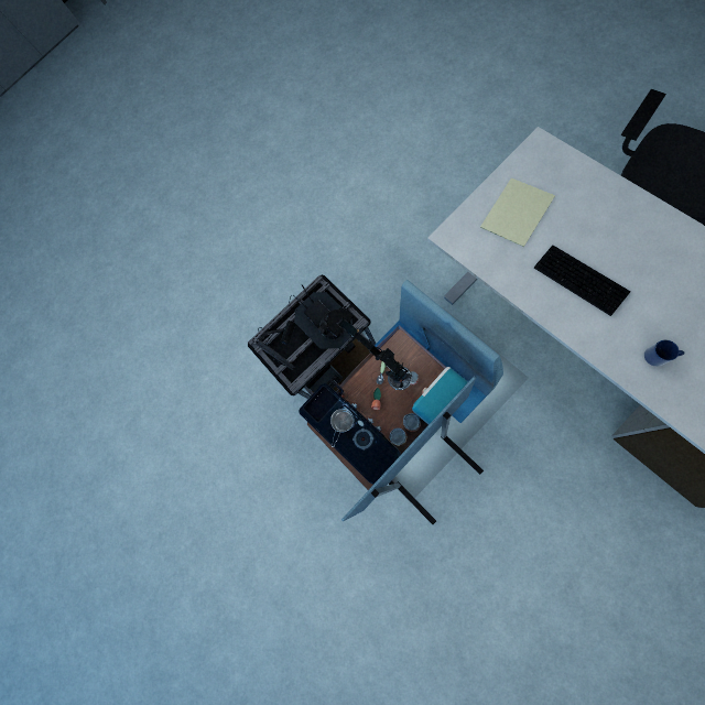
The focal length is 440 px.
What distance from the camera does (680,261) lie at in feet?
5.768

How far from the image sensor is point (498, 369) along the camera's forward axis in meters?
1.835

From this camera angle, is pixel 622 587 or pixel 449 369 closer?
pixel 449 369

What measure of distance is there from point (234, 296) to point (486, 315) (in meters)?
1.638

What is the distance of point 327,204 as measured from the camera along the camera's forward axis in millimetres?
2989

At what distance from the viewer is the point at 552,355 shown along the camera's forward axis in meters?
2.452

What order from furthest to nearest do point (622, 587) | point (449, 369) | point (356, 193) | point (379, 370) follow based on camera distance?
point (356, 193), point (622, 587), point (379, 370), point (449, 369)

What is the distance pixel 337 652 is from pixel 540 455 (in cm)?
148.1

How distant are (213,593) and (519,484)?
5.916 feet

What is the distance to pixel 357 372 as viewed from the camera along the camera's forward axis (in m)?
1.919

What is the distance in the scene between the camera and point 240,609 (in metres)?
2.407

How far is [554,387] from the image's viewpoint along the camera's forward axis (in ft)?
7.891

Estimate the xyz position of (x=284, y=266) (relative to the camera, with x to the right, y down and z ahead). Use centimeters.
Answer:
(-45.5, -58.1, 292.5)

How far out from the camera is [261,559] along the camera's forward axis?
2457 millimetres

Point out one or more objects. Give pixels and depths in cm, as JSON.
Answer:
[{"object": "blue mug", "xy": [664, 355], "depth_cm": 167.1}, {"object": "computer keyboard", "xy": [602, 288], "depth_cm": 176.9}]

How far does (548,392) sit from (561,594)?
1.005 m

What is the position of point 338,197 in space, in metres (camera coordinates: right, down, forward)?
(-0.094, -1.061, 2.987)

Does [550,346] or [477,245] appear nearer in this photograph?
[477,245]
